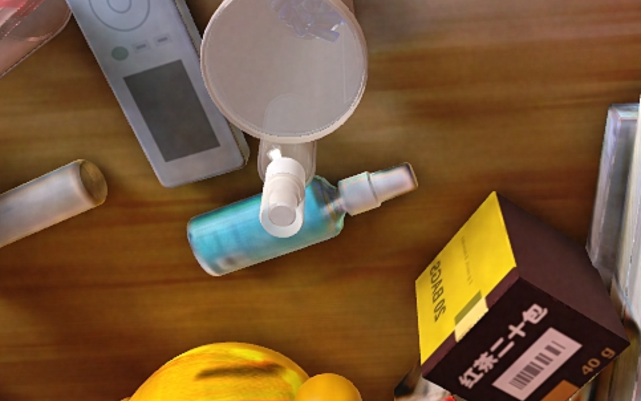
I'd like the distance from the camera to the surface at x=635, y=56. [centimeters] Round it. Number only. 38
